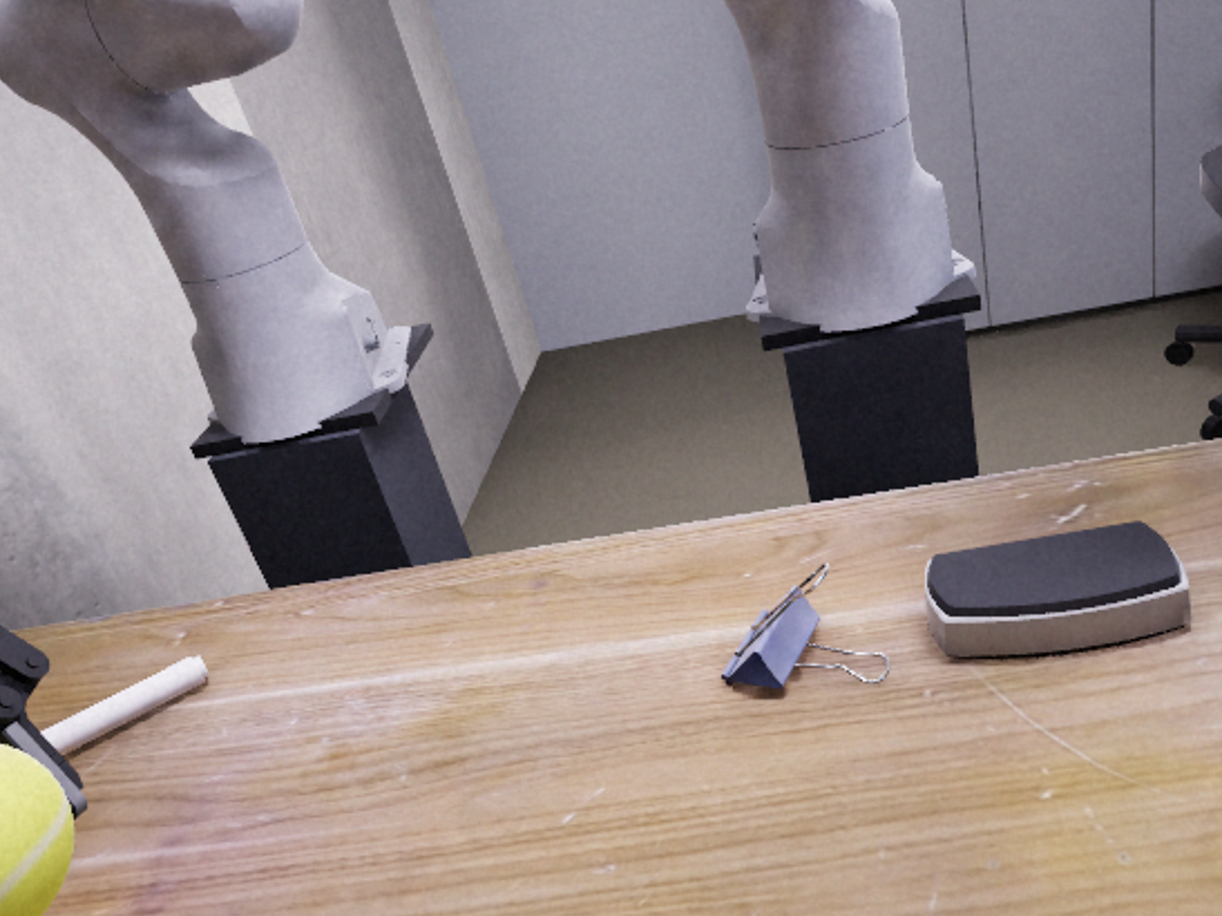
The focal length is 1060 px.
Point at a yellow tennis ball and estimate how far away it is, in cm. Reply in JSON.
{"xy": [5, 850], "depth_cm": 30.4}
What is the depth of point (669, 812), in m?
0.446
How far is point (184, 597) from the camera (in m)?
1.493
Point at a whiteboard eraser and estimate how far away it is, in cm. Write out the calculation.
Pixel: (1135, 593)
Opposite edges: (927, 616), (1186, 573)
Apparent size = √((1186 - 927)² + (616 - 573)²) = 263 px
Actual size ≈ 11.2 cm
Depth = focal length × actual size / apparent size = 1060 × 11.2 / 263 = 45.1 cm
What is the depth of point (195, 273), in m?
0.849
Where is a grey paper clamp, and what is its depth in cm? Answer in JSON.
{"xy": [760, 664], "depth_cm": 50.7}
